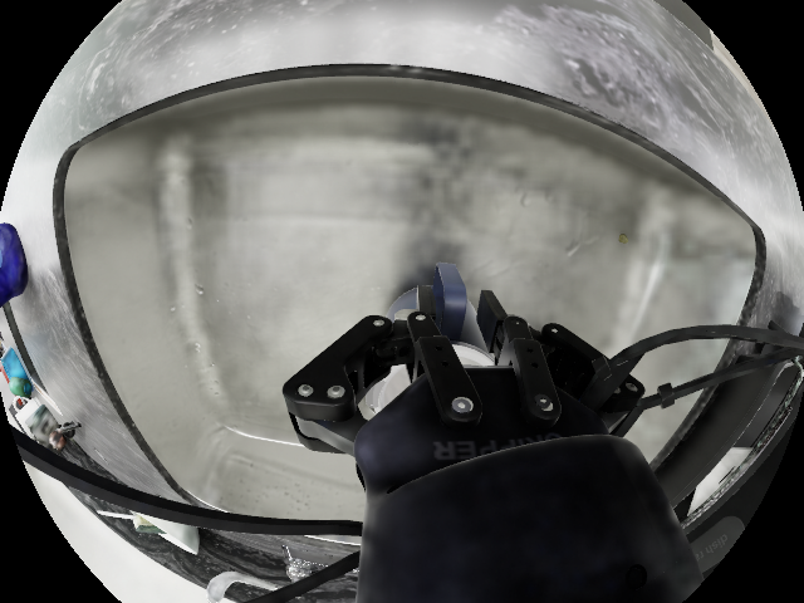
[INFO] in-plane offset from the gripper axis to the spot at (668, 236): 238mm right, then 51mm up.
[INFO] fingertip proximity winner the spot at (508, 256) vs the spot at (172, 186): The spot at (508, 256).
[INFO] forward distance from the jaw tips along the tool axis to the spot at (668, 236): 52mm.
